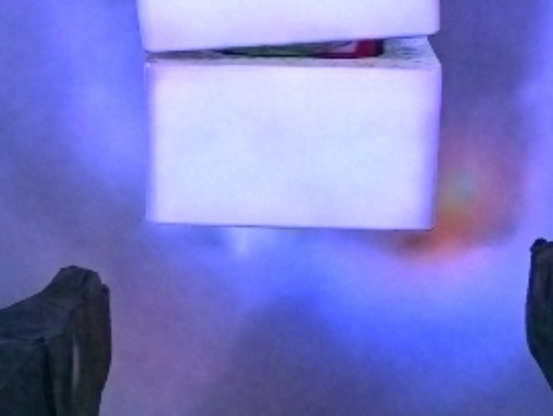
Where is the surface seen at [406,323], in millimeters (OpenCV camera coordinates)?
(20, 17, 190)

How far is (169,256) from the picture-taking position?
0.194 metres

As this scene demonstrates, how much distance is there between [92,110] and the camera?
0.192 metres

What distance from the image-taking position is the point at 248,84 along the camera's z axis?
15.4cm

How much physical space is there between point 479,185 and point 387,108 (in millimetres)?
43

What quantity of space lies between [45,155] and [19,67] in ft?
0.045

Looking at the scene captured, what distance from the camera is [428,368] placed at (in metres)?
0.184

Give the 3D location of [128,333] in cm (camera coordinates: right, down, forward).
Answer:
(-2.2, 1.9, 18.6)

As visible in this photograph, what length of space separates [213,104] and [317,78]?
0.013 meters

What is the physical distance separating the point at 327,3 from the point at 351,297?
59mm

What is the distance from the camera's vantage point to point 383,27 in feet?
0.497

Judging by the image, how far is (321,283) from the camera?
0.196m

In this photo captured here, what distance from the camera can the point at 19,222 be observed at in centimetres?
18.3

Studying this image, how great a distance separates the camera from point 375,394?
0.183 m

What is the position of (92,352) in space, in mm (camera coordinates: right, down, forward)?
(-21, 16, 142)

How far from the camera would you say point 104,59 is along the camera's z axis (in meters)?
0.191
